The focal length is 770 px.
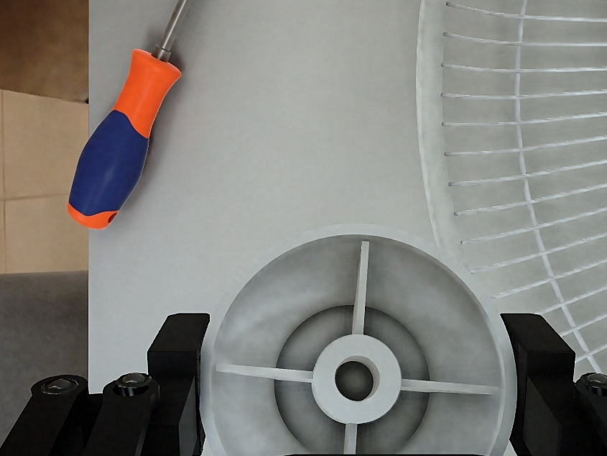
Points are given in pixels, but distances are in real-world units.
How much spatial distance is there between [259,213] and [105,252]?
12.1 cm

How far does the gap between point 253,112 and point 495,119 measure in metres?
0.134

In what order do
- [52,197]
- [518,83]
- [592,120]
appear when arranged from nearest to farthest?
1. [518,83]
2. [592,120]
3. [52,197]

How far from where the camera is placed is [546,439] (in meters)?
0.109

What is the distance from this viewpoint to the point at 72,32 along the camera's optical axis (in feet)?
4.834

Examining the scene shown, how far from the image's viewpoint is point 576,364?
0.313 meters

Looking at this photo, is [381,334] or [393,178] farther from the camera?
[393,178]

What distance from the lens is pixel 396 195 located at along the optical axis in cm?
36.0

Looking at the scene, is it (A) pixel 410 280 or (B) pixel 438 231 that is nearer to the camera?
(A) pixel 410 280

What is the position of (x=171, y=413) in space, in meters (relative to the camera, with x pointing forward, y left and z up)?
(0.106, 0.018, -0.026)

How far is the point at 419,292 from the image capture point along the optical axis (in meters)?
0.132

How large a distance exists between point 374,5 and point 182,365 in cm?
28.5

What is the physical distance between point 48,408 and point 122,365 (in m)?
0.374

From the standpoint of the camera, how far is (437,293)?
13.0 cm

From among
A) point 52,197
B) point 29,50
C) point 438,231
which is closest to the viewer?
point 438,231

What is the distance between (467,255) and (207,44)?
0.191 metres

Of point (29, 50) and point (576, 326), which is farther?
point (29, 50)

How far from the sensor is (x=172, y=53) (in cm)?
44.2

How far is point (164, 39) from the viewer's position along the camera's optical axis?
1.385 feet

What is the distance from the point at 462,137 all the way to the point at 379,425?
22.7 cm

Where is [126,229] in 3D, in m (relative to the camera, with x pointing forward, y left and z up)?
(0.462, 0.107, -0.001)

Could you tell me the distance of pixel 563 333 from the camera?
0.274 meters

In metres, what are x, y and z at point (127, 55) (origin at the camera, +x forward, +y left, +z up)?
(0.463, 0.106, 0.103)
